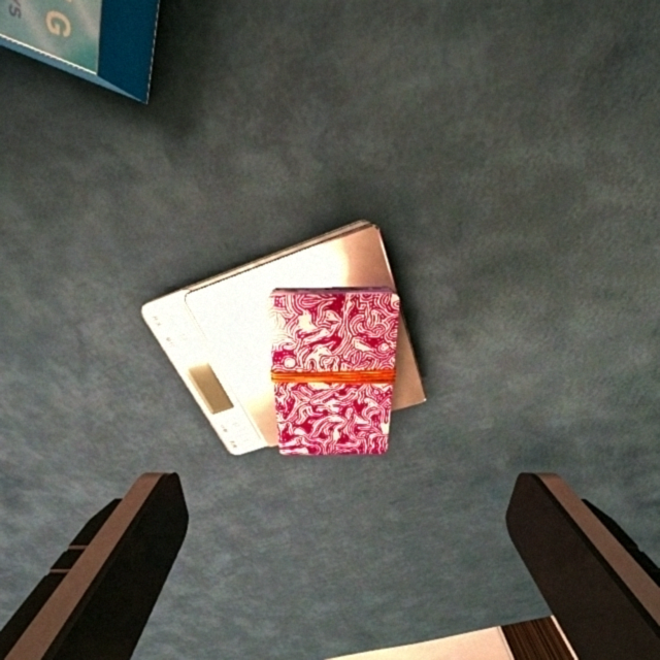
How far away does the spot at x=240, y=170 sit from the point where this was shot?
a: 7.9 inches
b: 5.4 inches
b
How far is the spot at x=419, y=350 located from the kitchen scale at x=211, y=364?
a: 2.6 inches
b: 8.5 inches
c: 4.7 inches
c
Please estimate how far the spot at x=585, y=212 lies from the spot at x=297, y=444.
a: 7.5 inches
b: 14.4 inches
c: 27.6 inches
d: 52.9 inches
a
